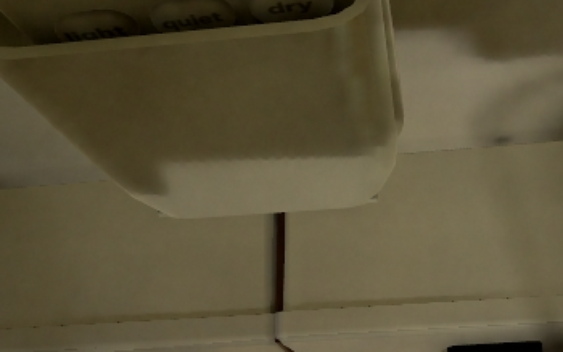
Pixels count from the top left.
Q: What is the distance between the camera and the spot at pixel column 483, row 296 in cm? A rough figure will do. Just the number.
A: 17
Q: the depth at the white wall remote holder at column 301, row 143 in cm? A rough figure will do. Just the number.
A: 12
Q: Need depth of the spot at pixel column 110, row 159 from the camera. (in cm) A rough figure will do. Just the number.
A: 12
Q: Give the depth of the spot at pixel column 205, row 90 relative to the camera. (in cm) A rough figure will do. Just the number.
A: 10
